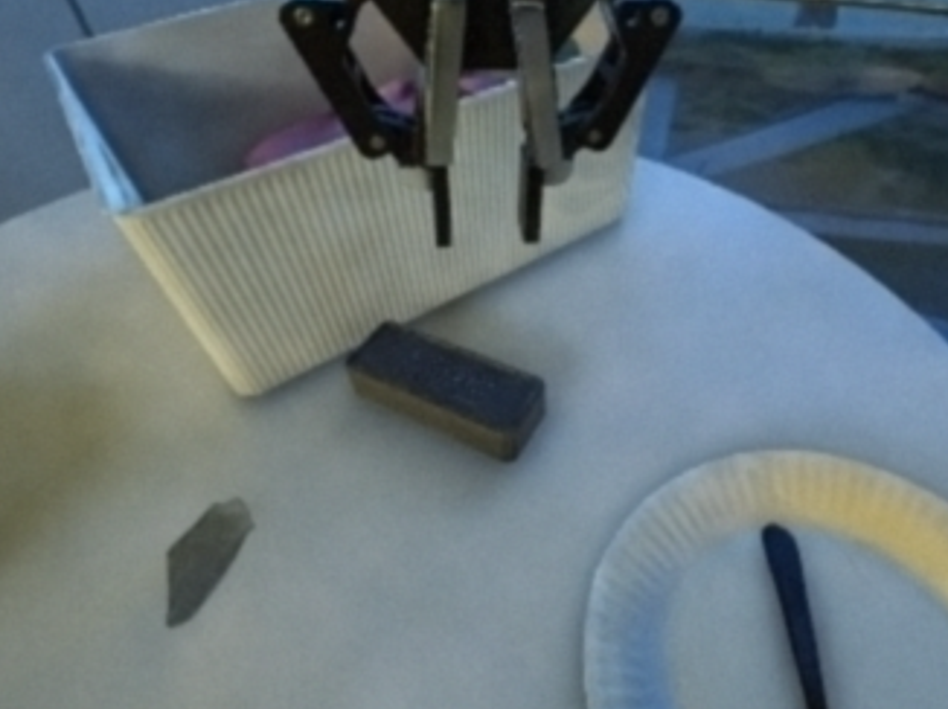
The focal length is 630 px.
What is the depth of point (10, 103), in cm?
79.7
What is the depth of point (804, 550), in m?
0.328
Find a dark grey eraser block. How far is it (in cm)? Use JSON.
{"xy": [408, 379], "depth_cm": 39.7}
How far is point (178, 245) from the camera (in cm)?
33.6
